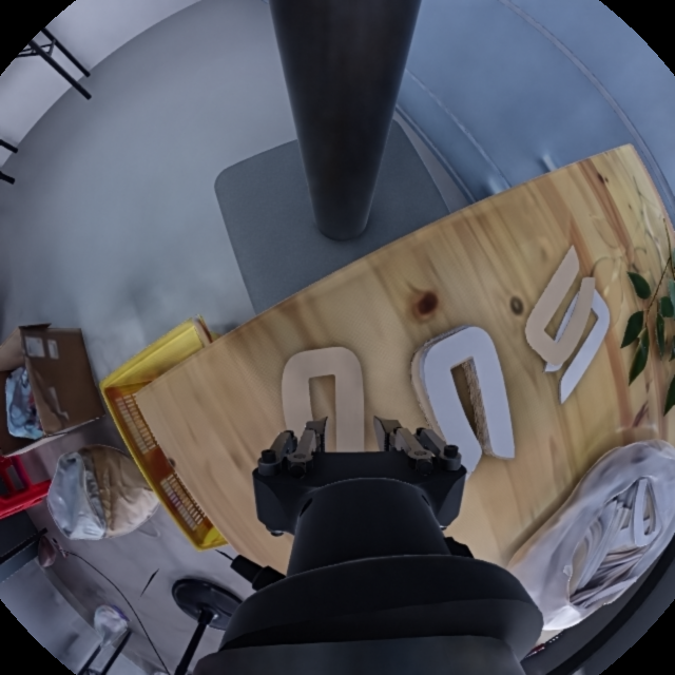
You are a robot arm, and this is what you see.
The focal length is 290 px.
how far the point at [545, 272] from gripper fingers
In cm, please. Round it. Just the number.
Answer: 23
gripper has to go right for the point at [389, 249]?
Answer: Yes.
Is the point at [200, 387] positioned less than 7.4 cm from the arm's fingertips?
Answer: No.
